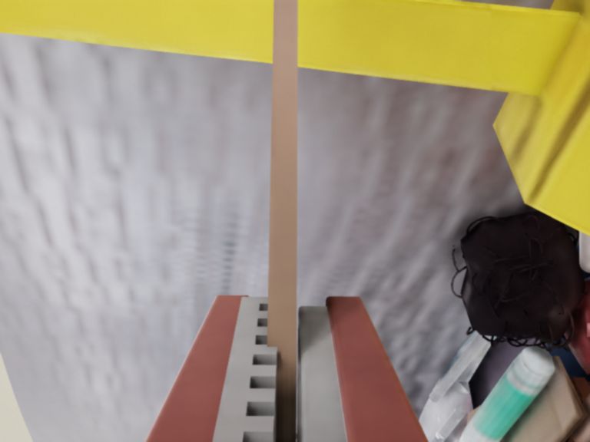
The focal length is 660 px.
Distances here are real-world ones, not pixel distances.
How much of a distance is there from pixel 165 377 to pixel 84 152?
32.2 centimetres

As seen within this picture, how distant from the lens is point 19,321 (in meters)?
0.627

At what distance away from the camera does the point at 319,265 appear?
0.506 m

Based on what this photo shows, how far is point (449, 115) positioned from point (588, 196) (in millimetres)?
121

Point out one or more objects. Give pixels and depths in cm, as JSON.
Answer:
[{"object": "long brown cardboard sheet", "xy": [282, 242], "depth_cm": 6.1}]

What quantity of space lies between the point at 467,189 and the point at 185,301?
10.58 inches

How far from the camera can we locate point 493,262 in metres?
0.431

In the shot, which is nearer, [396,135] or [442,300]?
[396,135]

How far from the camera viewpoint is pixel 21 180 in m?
0.452

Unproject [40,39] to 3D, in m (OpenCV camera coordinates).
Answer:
(-0.137, -0.098, 0.353)

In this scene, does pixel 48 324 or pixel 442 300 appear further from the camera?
pixel 48 324

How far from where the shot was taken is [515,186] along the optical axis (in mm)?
426

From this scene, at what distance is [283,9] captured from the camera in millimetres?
70

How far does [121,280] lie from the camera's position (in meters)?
0.544

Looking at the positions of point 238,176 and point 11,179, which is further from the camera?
point 11,179

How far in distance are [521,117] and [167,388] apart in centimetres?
49.8

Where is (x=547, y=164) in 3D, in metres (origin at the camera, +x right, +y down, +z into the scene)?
(0.108, -0.024, 0.281)

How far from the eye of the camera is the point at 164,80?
37.0 cm
